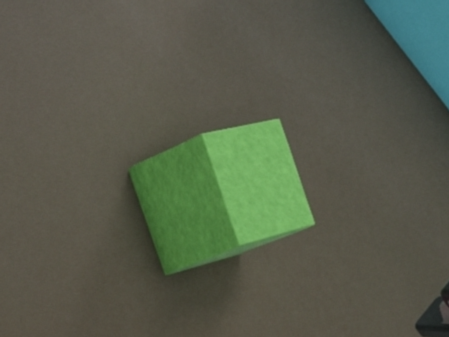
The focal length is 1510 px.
Does the width of the green block at 185,217 exceed 6 inches? Answer yes or no.
no
